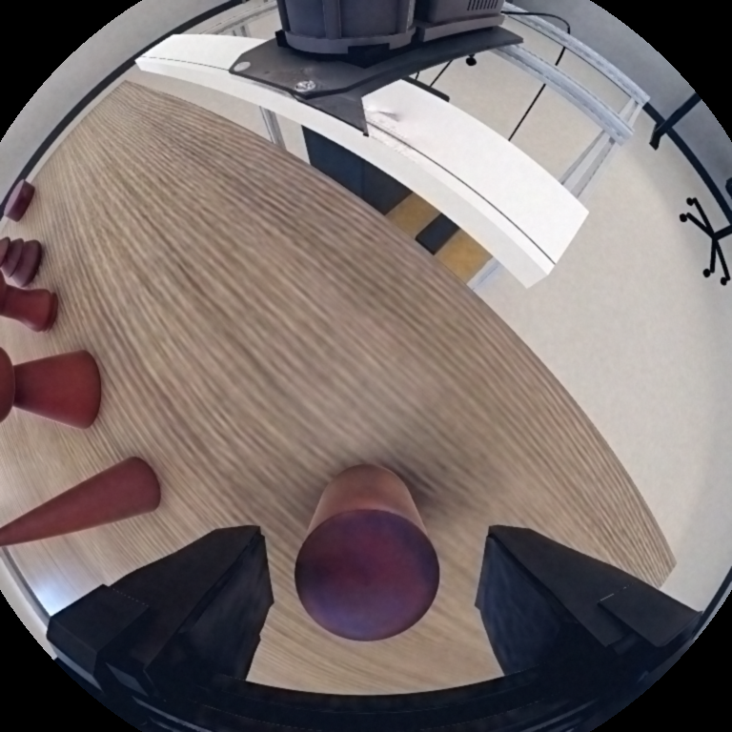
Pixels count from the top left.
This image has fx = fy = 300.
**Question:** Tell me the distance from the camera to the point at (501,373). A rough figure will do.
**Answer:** 10cm

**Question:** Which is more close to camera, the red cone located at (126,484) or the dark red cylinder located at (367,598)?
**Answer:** the dark red cylinder

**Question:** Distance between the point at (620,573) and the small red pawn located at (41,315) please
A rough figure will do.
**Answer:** 23cm

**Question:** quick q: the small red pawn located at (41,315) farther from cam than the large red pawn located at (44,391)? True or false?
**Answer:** true

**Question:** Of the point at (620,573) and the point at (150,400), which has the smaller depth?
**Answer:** the point at (620,573)

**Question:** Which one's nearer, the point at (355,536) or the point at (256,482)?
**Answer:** the point at (355,536)

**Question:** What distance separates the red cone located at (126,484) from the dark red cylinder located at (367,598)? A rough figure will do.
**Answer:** 9cm

